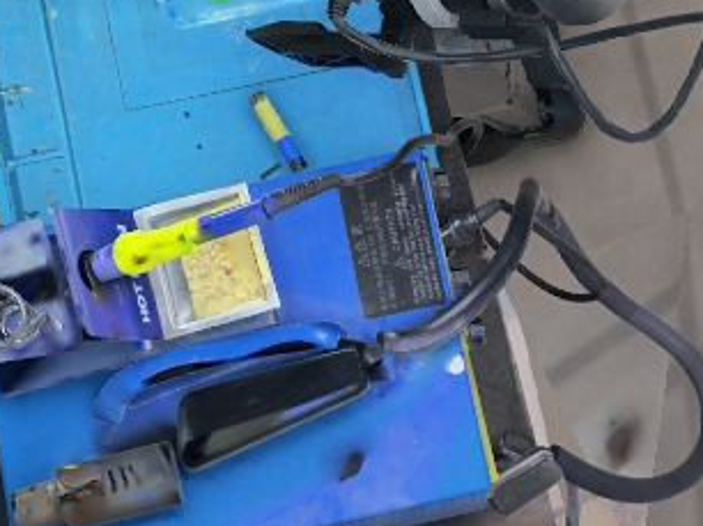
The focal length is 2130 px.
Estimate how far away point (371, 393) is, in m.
1.138
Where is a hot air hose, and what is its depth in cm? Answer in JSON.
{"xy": [580, 469], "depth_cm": 125.0}
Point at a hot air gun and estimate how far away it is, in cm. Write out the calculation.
Pixel: (329, 377)
Edge pixels: (177, 439), (381, 346)
Apparent size = sqrt((381 - 177)**2 + (439 - 346)**2) = 224 px
True size ~ 11.5 cm
Depth = focal length * true size / apparent size = 2130 * 11.5 / 224 = 109.4 cm
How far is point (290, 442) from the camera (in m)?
1.130
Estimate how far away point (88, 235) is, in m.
1.090
